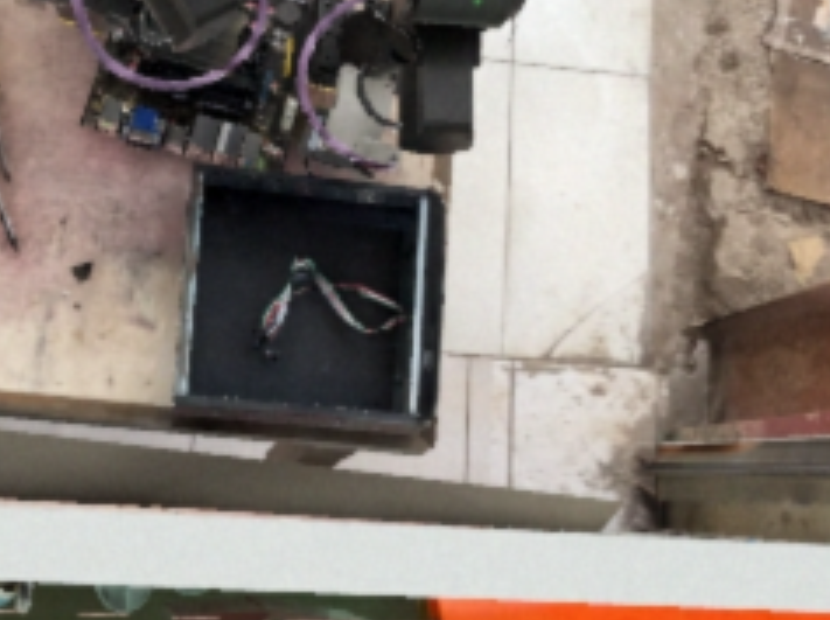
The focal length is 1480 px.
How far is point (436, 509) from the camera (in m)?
1.582
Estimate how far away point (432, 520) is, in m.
1.610
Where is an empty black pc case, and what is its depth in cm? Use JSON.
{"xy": [358, 302], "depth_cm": 120.6}
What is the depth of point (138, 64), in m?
1.233
